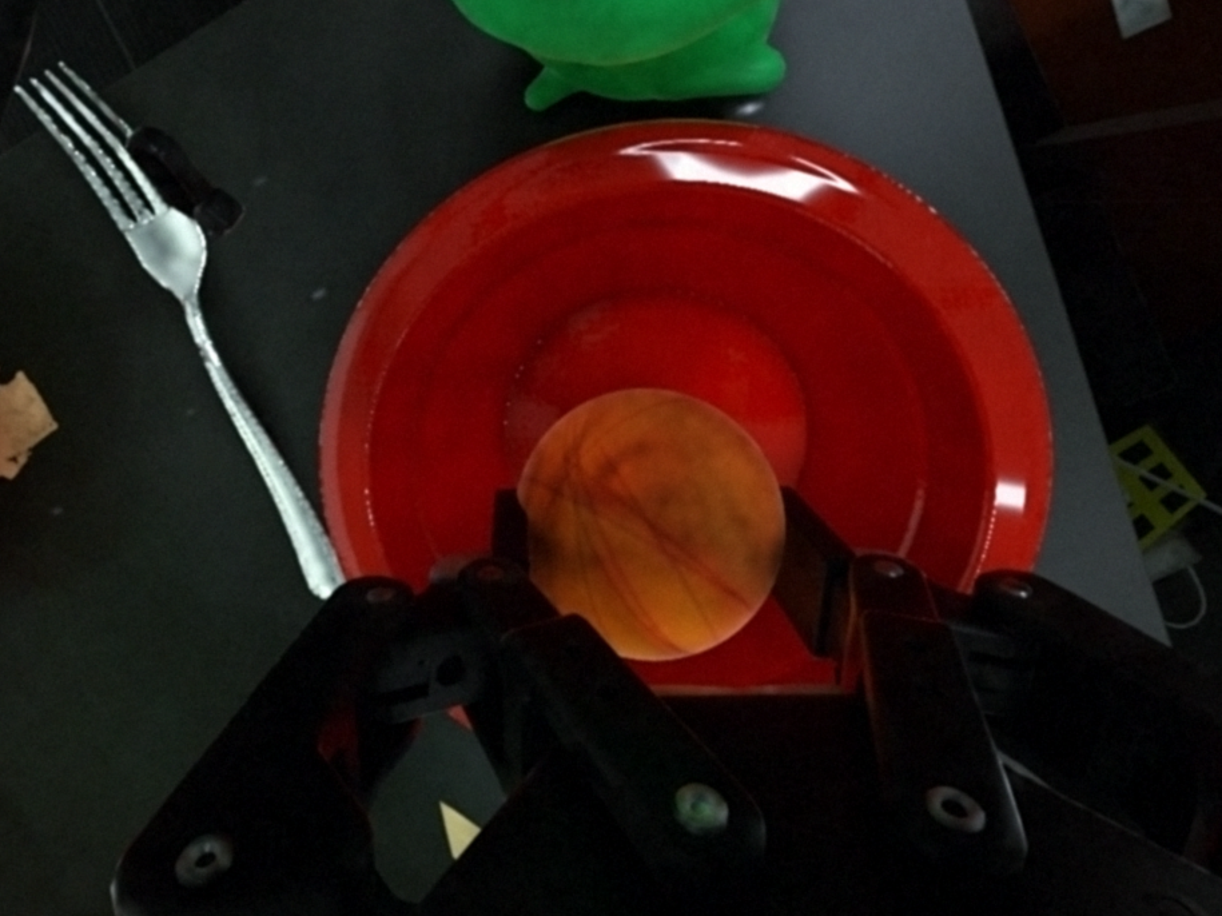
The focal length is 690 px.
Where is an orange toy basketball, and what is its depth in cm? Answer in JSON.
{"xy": [683, 564], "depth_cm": 12.9}
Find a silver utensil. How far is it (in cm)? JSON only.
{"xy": [168, 235], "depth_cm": 22.5}
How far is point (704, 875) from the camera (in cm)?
6.3
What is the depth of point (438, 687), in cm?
11.4
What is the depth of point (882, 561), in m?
0.12
